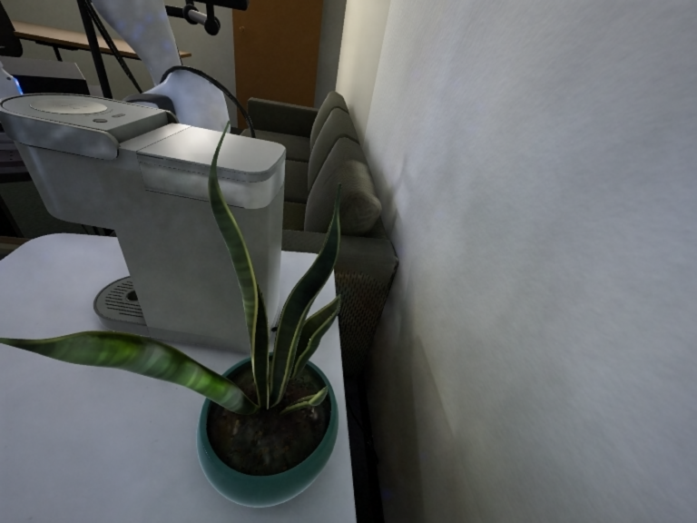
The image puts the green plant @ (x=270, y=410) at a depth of 0.312m.
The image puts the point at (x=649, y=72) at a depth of 0.256m.
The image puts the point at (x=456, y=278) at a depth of 0.537m.
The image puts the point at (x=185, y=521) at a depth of 0.299m.
